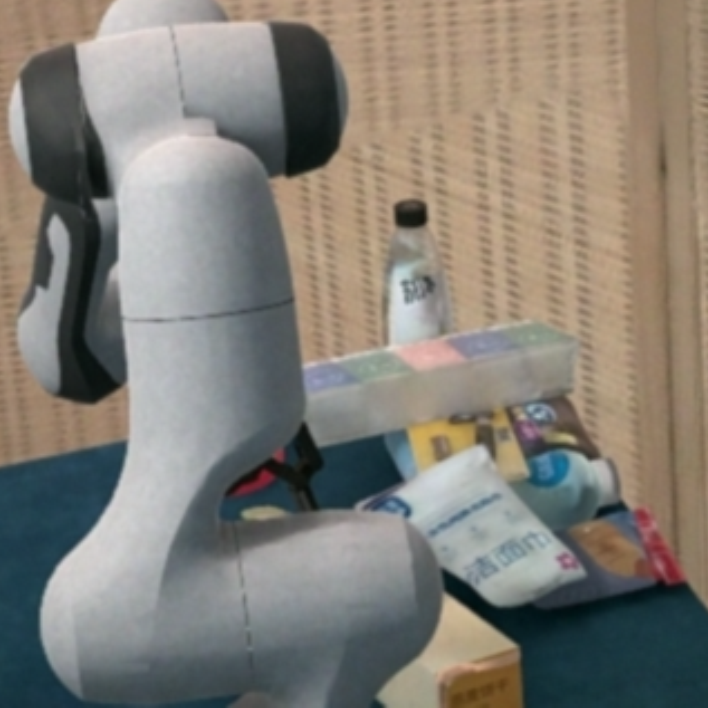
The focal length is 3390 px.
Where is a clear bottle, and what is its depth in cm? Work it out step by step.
Pixel: (409, 271)
Opposite edges: (384, 284), (448, 284)
Apparent span = 448 - 384 = 64 px
Physical span: about 5.7 cm
Distance from the camera = focal length * physical span / apparent span = 3390 * 5.7 / 64 = 301.9 cm
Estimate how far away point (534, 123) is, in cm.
370.3
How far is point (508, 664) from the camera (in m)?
2.61
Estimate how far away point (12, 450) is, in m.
3.84
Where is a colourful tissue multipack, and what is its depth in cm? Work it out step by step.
Pixel: (474, 365)
Opposite edges: (432, 337), (450, 417)
Apparent span = sqrt((450 - 432)^2 + (417 - 337)^2) = 82 px
Physical span: about 7.6 cm
Distance from the camera = focal length * physical span / apparent span = 3390 * 7.6 / 82 = 314.2 cm
